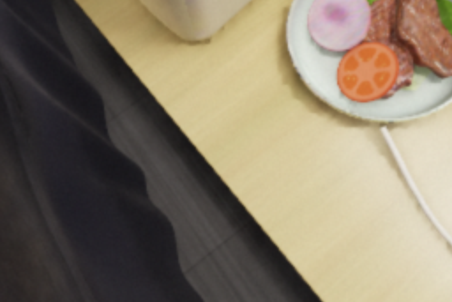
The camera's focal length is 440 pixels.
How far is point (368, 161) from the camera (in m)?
0.472
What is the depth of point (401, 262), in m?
0.438
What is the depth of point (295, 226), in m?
0.459
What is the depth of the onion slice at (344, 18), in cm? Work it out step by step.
Real size ≈ 7.1 cm
Endpoints: (307, 18), (370, 18)
Size in pixels = 370 − 307 = 63 px
Depth = focal length × real size / size in pixels = 440 × 7.1 / 63 = 49.6 cm
